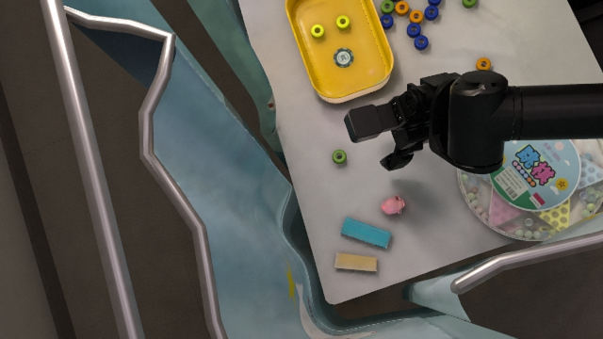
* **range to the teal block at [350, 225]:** 1.30 m
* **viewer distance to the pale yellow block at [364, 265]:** 1.29 m
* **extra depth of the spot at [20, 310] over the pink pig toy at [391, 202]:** 0.56 m
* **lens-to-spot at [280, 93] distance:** 1.38 m
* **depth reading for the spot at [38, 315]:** 1.93 m
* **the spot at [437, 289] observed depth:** 0.69 m
